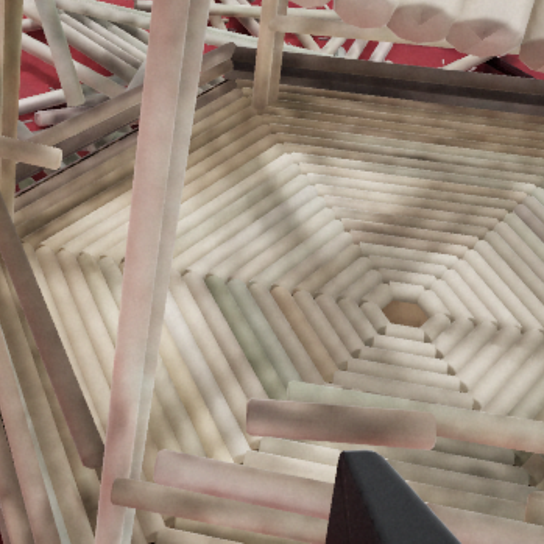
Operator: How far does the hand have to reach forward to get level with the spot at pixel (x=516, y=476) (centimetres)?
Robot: about 9.2 cm
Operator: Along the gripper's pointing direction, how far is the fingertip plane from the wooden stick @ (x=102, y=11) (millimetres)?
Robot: about 334 mm
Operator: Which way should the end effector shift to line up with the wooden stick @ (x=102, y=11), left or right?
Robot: left
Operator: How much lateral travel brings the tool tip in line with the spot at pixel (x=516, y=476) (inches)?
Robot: right 3.0 in
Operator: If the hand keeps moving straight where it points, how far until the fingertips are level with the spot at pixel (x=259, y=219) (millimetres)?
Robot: about 177 mm
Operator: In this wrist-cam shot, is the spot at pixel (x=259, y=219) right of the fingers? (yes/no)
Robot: yes
